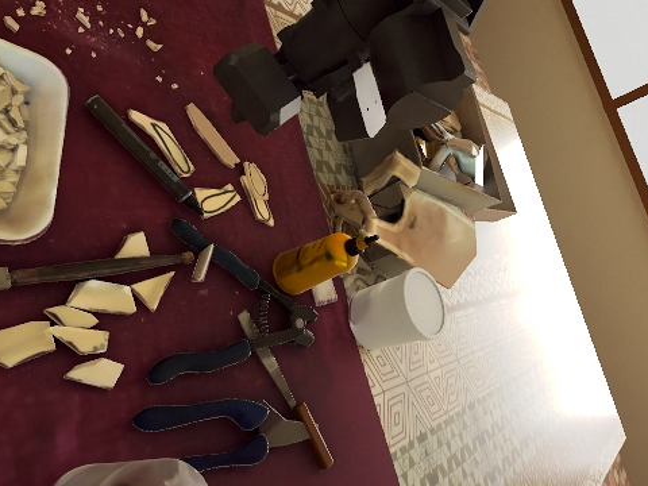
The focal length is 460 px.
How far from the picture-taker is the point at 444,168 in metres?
0.77

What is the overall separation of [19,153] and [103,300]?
121 millimetres

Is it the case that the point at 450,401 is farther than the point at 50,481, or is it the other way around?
the point at 450,401

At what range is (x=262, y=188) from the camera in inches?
20.37

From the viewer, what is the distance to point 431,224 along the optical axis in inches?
25.19

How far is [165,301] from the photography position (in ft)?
1.34

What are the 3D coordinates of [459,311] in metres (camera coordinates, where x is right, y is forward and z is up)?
(0.228, 0.758, -0.114)

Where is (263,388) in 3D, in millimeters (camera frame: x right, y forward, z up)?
(-57, 447, -139)

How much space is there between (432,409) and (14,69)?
0.58 meters

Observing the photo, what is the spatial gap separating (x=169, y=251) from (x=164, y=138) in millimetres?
113

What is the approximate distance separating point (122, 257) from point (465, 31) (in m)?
0.32

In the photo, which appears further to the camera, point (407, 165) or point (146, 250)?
point (407, 165)

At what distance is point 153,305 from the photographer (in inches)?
15.48

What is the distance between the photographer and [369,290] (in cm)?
55.3

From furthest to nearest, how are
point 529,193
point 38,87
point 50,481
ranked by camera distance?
1. point 529,193
2. point 38,87
3. point 50,481

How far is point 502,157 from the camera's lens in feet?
3.86

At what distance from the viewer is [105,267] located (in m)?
0.37
